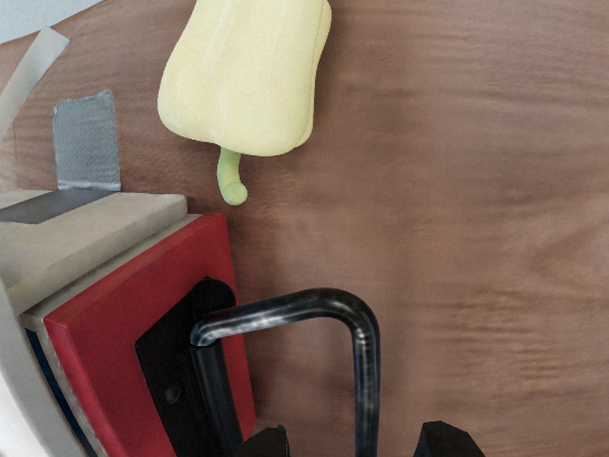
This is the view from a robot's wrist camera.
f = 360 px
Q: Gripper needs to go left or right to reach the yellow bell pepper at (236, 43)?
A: left
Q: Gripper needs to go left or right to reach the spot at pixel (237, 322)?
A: left
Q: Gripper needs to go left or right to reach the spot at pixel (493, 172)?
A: right
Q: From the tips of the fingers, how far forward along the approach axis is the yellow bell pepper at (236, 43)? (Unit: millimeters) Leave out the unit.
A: 23
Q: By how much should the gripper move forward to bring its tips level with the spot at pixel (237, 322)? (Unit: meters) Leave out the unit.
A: 0.022
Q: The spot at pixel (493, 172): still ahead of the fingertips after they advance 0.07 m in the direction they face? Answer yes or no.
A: No
